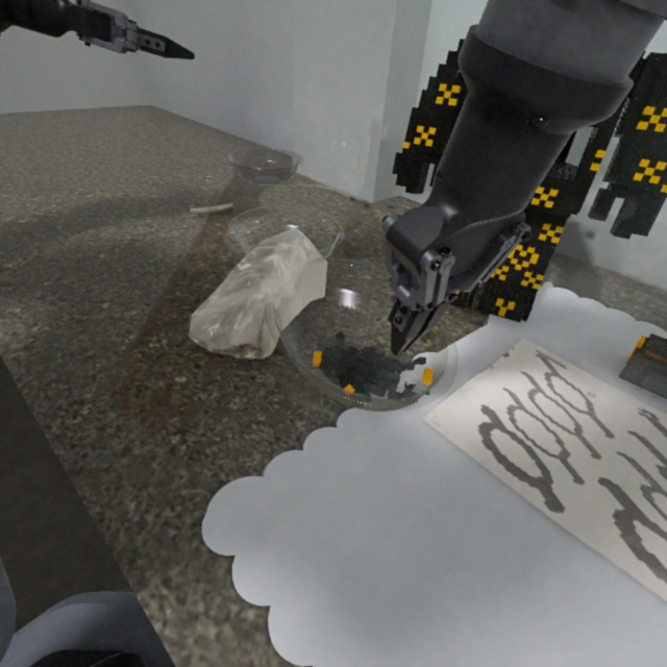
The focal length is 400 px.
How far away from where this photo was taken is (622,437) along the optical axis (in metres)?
0.360

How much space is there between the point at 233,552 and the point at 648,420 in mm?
382

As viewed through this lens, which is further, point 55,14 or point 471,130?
point 55,14

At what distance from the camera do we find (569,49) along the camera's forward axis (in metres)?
0.139

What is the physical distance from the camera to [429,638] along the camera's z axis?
0.233 m

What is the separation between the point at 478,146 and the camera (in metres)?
0.178

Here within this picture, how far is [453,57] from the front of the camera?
1.403ft

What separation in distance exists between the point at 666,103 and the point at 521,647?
45.8 centimetres

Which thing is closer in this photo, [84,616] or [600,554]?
[600,554]

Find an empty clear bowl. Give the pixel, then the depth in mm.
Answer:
[279,165], 957 mm

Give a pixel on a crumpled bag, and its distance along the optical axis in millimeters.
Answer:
(281, 261), 426 millimeters

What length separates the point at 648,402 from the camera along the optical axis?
401 mm

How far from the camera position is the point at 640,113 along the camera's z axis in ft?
1.260

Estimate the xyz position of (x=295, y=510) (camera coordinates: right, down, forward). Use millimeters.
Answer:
(-27, 127, 290)

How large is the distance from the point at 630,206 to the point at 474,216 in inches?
12.75

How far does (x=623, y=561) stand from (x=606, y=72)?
0.964ft

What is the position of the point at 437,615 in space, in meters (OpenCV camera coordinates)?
(0.062, 0.169, 0.242)

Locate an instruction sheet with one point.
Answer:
(537,410)

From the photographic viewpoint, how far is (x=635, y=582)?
0.264m

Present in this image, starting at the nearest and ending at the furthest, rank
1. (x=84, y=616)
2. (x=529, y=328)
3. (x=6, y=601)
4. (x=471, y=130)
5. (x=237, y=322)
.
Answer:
(x=471, y=130), (x=6, y=601), (x=237, y=322), (x=529, y=328), (x=84, y=616)
